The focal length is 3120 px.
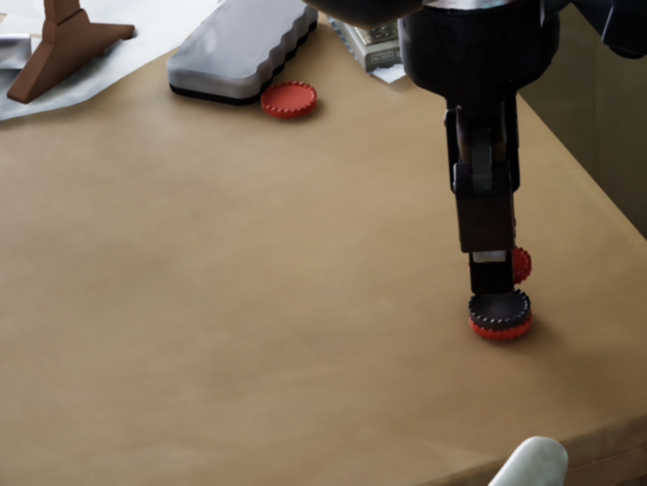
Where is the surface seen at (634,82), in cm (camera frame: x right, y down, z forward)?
(26.8, -13.8, 268.6)

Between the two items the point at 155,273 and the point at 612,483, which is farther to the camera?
the point at 155,273

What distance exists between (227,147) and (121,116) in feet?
0.242

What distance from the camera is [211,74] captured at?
181.0 cm

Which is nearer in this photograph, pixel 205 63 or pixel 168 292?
pixel 168 292

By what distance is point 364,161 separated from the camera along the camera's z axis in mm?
1761

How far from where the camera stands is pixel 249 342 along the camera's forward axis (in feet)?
5.341

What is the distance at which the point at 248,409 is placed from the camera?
5.190ft

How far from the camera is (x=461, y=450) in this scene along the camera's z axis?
5.066 ft

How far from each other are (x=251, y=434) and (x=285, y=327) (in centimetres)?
8.9

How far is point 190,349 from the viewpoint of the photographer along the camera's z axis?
1.626 m

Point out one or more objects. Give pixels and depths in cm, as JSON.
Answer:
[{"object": "brown game rack", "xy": [69, 24], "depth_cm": 184.3}, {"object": "small dark disc", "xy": [508, 314], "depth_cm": 161.8}, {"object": "red disc", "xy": [296, 99], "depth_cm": 181.0}]

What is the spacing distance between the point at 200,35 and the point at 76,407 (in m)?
0.332

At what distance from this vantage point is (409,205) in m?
1.722

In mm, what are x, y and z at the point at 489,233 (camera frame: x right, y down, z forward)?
(81, -5, 1529)

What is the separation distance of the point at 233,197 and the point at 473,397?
230 mm

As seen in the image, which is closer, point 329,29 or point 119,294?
point 119,294

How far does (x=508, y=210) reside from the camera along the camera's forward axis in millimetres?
1511
